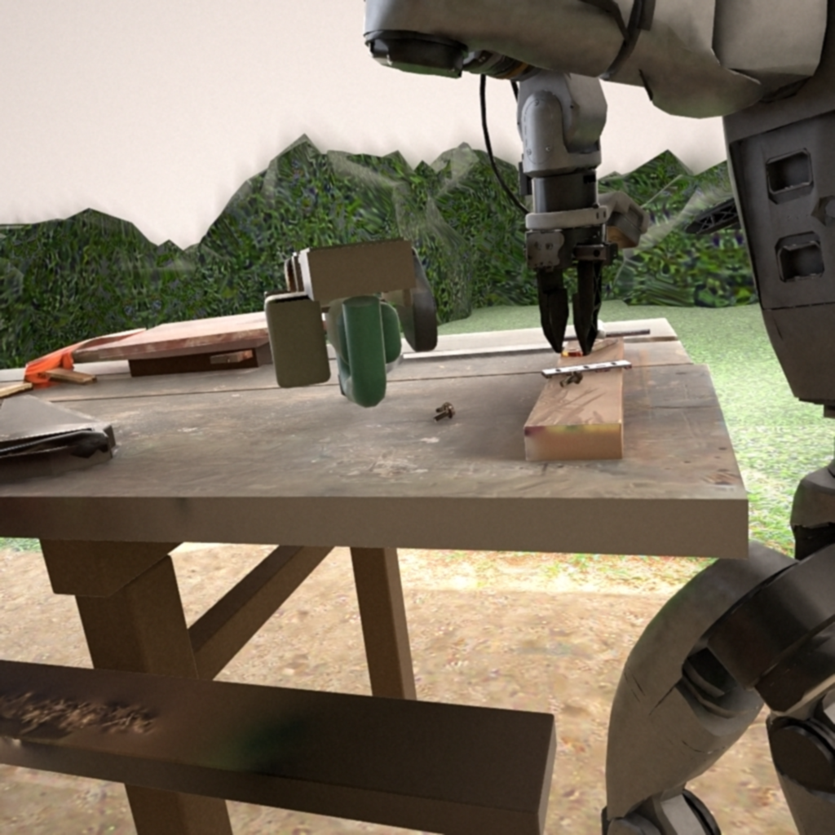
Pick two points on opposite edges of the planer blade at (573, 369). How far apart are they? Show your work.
Physical span ~ 7.8 cm
Edge pixels: (541, 374), (630, 363)
Span in pixels = sqrt((630 - 541)**2 + (374 - 363)**2) = 90 px
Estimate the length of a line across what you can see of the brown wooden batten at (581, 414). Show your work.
Physical span ~ 6.5 cm
Edge pixels: (530, 414), (622, 414)
Span in pixels = 622 - 530 = 92 px
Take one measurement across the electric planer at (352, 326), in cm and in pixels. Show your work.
Physical span ~ 15.1 cm
Edge pixels: (269, 336), (436, 316)
Span in pixels = sqrt((436 - 269)**2 + (336 - 316)**2) = 168 px
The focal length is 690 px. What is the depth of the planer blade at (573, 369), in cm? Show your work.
Depth = focal length * physical span / span in pixels = 690 * 7.8 / 90 = 59.8 cm
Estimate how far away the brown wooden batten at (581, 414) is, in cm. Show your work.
Depth = focal length * physical span / span in pixels = 690 * 6.5 / 92 = 48.8 cm
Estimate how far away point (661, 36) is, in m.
0.393
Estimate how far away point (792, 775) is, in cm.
78.1
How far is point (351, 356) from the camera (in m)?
0.556
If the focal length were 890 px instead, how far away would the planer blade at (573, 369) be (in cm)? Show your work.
Depth = focal length * physical span / span in pixels = 890 * 7.8 / 90 = 77.1 cm
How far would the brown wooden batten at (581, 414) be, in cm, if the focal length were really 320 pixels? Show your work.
Depth = focal length * physical span / span in pixels = 320 * 6.5 / 92 = 22.6 cm
